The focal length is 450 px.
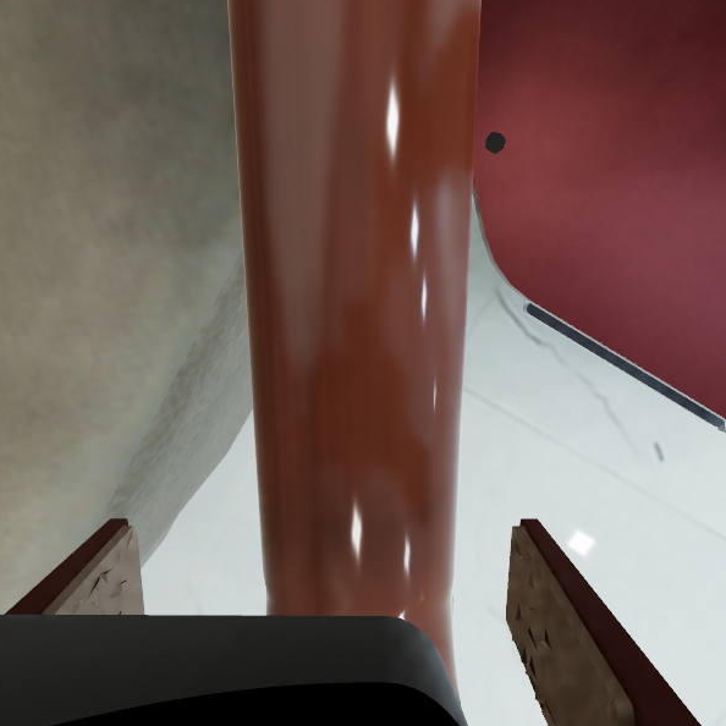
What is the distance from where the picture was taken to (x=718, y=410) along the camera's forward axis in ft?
1.077

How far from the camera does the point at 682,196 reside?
0.302m

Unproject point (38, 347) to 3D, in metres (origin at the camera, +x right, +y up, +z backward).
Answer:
(-0.115, 0.005, -0.160)

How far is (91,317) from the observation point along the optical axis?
0.158 metres

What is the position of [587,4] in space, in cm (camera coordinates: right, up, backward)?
(14.2, 22.8, -28.2)

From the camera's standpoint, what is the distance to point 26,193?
14.6 centimetres

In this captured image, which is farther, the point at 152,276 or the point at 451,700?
the point at 152,276

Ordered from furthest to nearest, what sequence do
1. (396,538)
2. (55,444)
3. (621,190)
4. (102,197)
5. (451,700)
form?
1. (621,190)
2. (55,444)
3. (102,197)
4. (396,538)
5. (451,700)

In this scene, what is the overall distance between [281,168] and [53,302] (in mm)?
112

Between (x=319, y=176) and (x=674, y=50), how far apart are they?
32.9 cm

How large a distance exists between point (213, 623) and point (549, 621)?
7.0 centimetres

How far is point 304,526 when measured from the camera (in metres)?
0.107

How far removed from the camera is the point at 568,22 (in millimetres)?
285

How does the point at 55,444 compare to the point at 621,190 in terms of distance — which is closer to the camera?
the point at 55,444

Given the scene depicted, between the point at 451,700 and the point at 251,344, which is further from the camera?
the point at 251,344

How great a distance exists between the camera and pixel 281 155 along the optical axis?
0.303 ft

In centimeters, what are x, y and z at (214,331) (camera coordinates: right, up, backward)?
(-6.2, 1.3, -18.8)

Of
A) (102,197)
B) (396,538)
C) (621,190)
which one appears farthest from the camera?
(621,190)

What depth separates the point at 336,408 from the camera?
0.328 ft

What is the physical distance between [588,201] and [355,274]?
27.6 centimetres

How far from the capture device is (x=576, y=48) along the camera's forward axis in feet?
0.942

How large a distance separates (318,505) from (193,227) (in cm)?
10.7

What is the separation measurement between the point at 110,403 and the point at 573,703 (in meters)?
0.169
